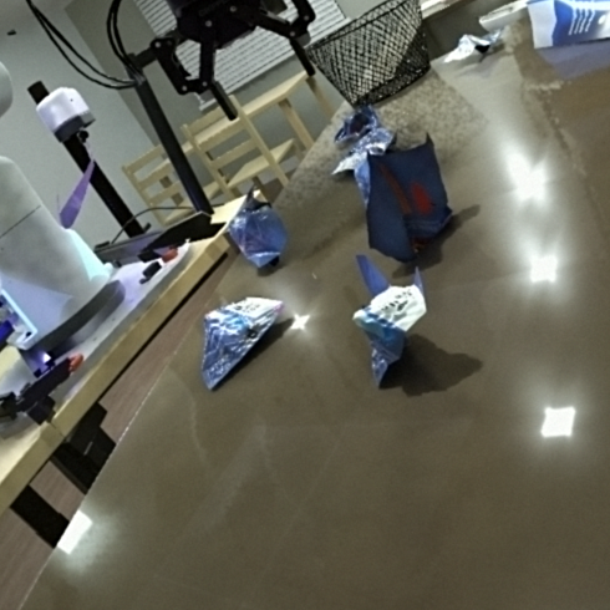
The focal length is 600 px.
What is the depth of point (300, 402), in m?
0.29
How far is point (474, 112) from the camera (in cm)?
53.4
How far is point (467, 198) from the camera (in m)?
0.38
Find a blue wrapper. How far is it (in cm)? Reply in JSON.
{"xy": [259, 223], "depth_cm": 46.4}
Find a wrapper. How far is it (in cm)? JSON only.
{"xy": [223, 326], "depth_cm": 36.9}
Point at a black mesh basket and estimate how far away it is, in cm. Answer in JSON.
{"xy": [416, 76], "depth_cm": 80.7}
